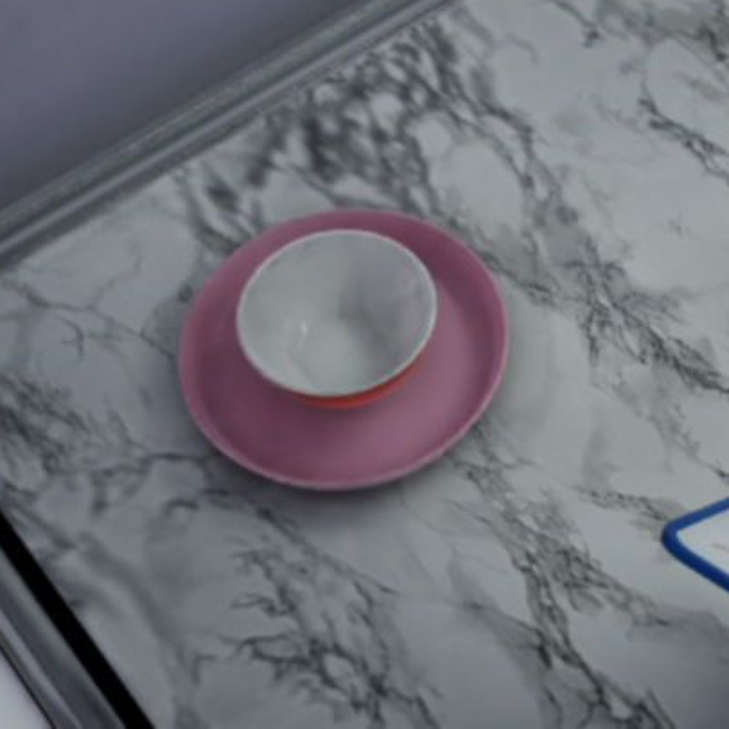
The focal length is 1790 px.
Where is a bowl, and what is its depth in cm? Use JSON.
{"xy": [334, 334], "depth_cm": 109.8}
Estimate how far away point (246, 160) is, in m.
1.195
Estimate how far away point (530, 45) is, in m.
1.242
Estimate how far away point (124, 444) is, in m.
1.078
